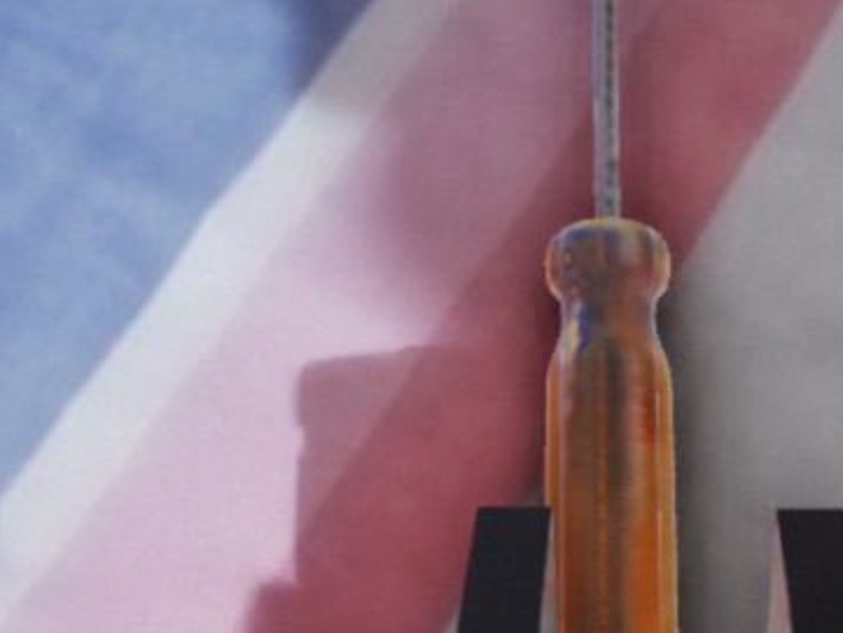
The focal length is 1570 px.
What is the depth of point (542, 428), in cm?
19.5
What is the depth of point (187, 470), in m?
0.19
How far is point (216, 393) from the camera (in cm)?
19.5
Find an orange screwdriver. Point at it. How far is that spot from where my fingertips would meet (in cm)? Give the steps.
Where the fingertips would meet: pixel (662, 588), depth: about 15.9 cm
Orange screwdriver: pixel (624, 447), depth: about 17.7 cm
Forward = object depth - fingertip depth = 17.7 - 15.9 = 1.8 cm
Right of the fingertips: about -0.4 cm
Down from the fingertips: about -1.5 cm
Distance = sqrt(forward^2 + right^2 + down^2) = sqrt(1.8^2 + (-0.4)^2 + (-1.5)^2) = 2.4 cm
